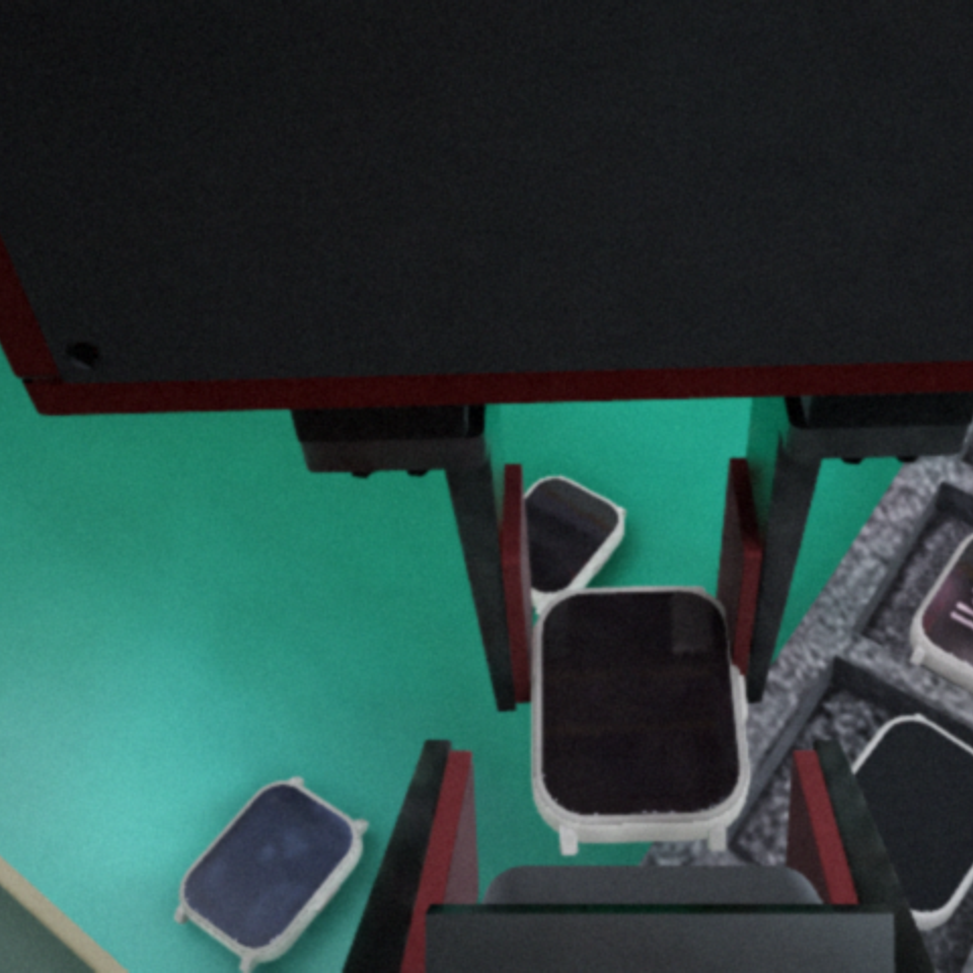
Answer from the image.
Before I do anything, I need to know how wide the smartwatch near (676, 751) is. I need it in cm. Number only.
3.8
Depth estimate for the smartwatch near (676, 751), please. I need it in cm. Number only.
21.3
